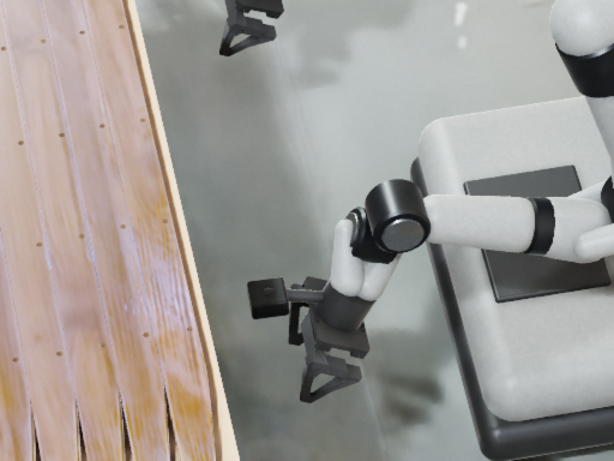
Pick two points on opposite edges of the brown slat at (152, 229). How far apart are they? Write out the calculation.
Actual span ~ 4.0 cm
Edges: (132, 234), (173, 225)
Span in pixels = sqrt((173 - 132)**2 + (234 - 225)**2) = 42 px
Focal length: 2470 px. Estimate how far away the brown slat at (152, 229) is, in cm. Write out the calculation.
Depth = focal length * actual span / span in pixels = 2470 * 4.0 / 42 = 235.2 cm
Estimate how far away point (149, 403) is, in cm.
218.5
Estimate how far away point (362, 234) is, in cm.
271.2
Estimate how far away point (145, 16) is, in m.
3.71
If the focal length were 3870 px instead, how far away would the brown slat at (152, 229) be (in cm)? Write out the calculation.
Depth = focal length * actual span / span in pixels = 3870 * 4.0 / 42 = 368.6 cm
